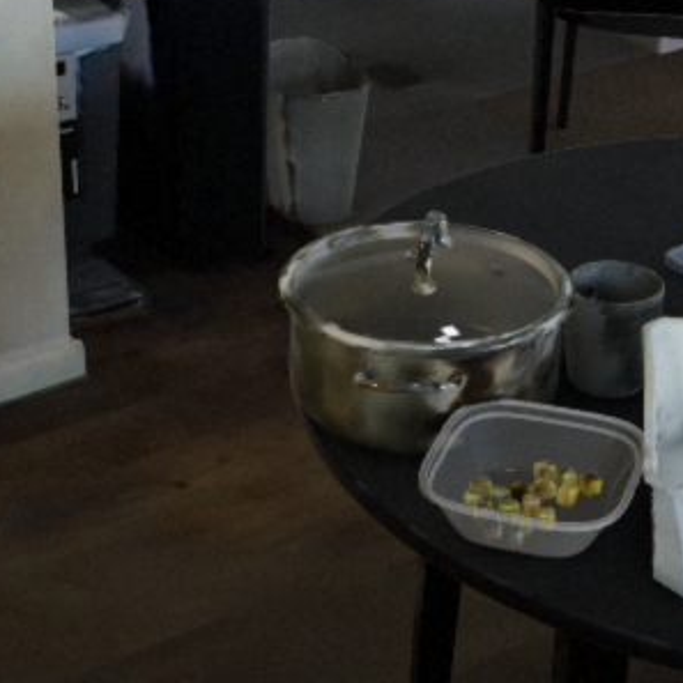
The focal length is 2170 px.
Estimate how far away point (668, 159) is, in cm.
246.9
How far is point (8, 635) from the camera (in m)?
2.891
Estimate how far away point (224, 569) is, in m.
3.047
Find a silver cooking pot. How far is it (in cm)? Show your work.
Pixel: (339, 401)
Edges: (292, 382), (558, 363)
Apparent span = sqrt((558 - 292)**2 + (382 - 363)**2) = 267 px
Physical span ~ 23.5 cm
Depth = focal length * physical span / apparent span = 2170 * 23.5 / 267 = 191.0 cm
